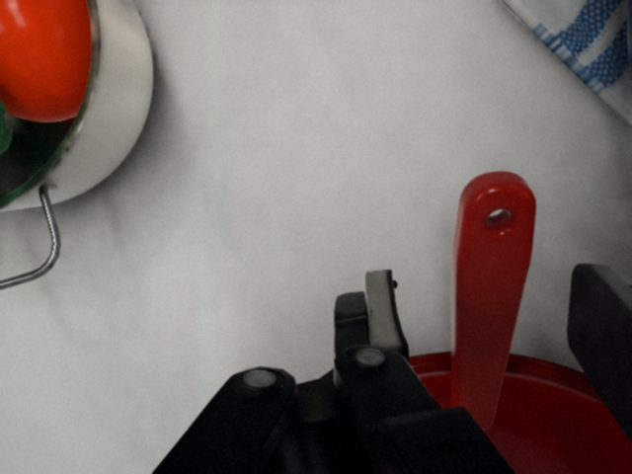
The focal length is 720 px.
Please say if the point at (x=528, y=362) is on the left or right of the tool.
I'm going with right.
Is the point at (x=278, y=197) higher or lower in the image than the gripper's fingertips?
In the image, the point at (x=278, y=197) appears higher than the gripper's fingertips.
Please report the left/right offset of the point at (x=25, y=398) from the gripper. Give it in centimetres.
For the point at (x=25, y=398): 14.0 centimetres left.
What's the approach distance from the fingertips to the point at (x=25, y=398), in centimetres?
About 6.3 centimetres, forward only.
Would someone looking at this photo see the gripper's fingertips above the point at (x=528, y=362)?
Yes.
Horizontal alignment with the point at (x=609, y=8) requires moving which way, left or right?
Going by the photo, right.
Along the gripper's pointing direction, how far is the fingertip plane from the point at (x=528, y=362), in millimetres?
Something like 16 millimetres.
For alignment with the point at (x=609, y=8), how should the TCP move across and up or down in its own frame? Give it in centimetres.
It's 5.5 centimetres right and 5.9 centimetres up.
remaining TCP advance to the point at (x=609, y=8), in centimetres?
9.2 centimetres.
